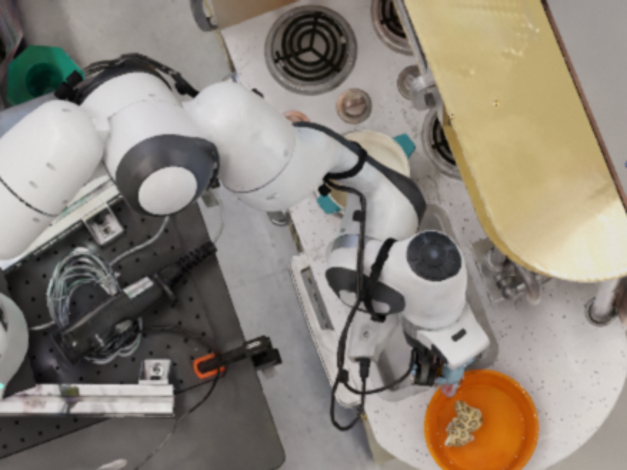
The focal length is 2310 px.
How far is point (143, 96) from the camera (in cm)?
268.1
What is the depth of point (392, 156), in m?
3.333
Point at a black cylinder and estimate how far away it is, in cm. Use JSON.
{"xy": [102, 325], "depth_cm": 307.4}
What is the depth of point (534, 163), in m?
2.912
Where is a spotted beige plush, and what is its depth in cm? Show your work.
Location: (459, 427)
Endpoints: (456, 446), (470, 407)
Apparent span = √((470 - 456)² + (446 - 407)²) = 41 px
Real span ≈ 6.0 cm
Distance from the camera = focal length × real span / apparent span = 2310 × 6.0 / 41 = 338.0 cm
